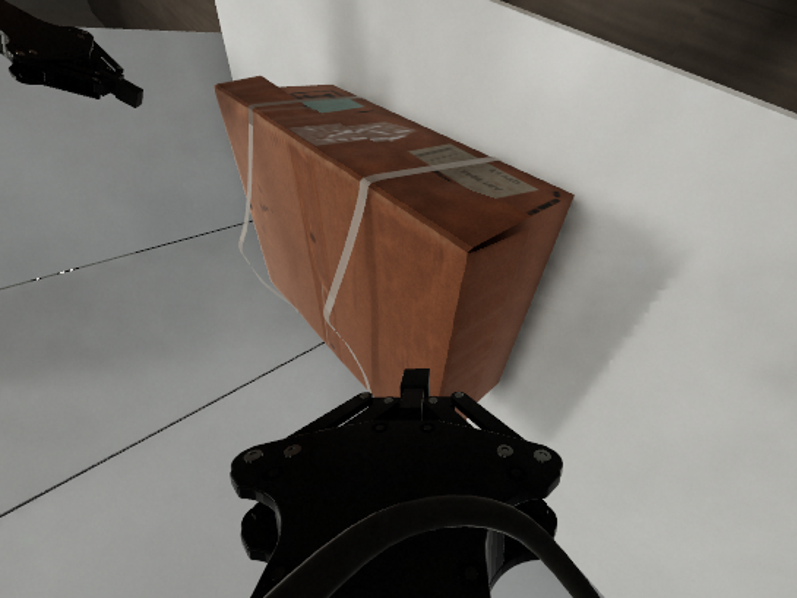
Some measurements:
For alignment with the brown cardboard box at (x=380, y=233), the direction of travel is left.
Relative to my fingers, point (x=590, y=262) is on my right.
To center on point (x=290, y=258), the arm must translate left.
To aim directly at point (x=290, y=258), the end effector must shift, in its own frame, up.
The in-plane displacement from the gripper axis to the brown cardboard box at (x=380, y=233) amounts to 36 millimetres to the left and 64 millimetres up.
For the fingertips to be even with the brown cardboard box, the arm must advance 107 millimetres.
